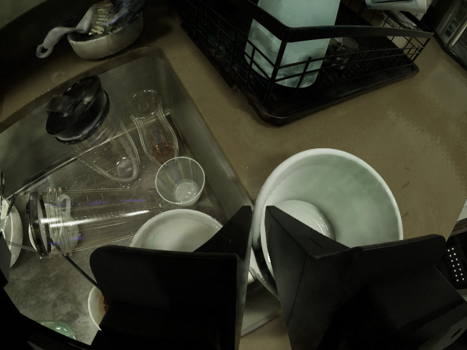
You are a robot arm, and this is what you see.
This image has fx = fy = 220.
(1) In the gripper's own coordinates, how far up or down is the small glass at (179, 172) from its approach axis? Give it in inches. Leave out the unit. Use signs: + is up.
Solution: -2.4
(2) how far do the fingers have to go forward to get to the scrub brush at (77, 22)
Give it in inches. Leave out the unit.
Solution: 7.9
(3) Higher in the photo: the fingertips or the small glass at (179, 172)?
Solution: the small glass at (179, 172)
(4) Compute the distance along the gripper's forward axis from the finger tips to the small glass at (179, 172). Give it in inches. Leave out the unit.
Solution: 10.1
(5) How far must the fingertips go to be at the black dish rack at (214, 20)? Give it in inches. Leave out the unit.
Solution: 14.4
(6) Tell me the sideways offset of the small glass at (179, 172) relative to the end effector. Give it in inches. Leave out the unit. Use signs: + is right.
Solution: -4.1
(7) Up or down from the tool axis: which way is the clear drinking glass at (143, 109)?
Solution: up
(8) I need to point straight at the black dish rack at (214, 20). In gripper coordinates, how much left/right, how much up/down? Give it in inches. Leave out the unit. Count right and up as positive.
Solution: -1.8, 8.1
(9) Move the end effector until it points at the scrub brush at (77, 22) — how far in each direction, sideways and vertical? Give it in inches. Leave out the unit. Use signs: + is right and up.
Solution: -10.2, 8.2
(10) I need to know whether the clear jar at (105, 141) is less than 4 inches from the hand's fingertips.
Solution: no
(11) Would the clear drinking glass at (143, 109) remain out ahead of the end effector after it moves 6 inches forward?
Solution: yes
